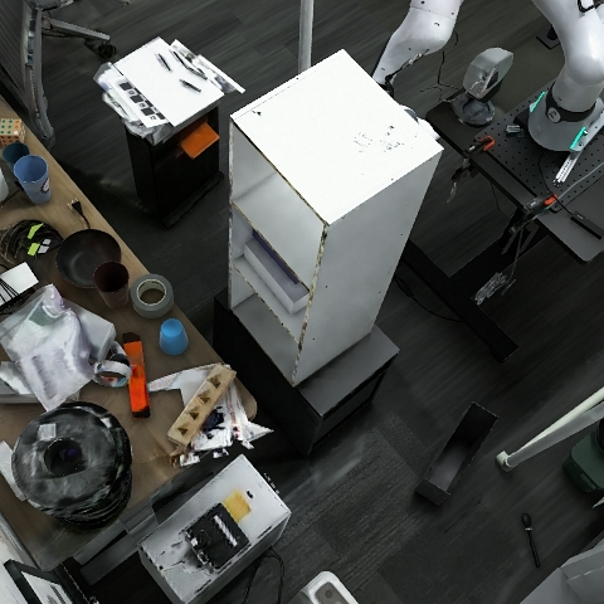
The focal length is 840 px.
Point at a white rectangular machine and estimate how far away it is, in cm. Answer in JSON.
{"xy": [171, 573], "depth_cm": 225.8}
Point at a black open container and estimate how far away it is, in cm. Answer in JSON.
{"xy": [453, 451], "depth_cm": 283.5}
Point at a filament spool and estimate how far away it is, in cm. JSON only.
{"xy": [24, 459], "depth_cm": 162.7}
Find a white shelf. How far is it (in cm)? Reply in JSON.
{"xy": [366, 154], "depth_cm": 164.9}
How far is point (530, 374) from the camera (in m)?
2.972
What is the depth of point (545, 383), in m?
2.961
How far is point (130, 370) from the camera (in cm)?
208.7
